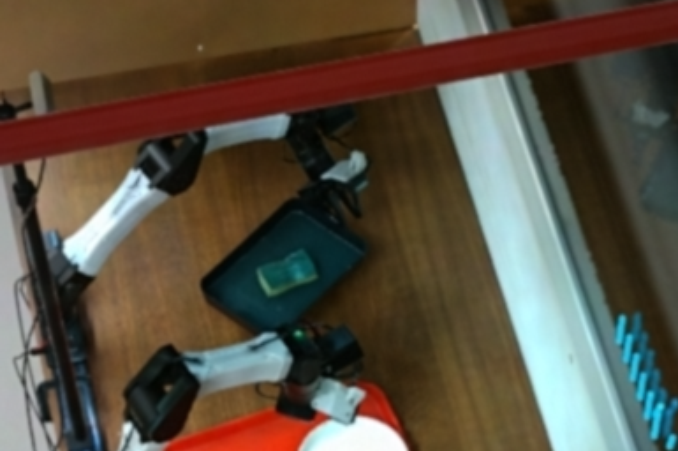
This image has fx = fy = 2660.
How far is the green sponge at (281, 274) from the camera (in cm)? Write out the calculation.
Actual size ≈ 9.9 cm
Opposite edges: (260, 283), (312, 262)
Apparent size = √((312 − 260)² + (283 − 262)²) = 56 px
Depth = focal length × actual size ÷ apparent size = 2660 × 9.9 ÷ 56 = 470.2 cm
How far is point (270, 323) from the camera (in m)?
4.630
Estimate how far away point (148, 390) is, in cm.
405.5
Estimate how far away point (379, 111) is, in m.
4.932
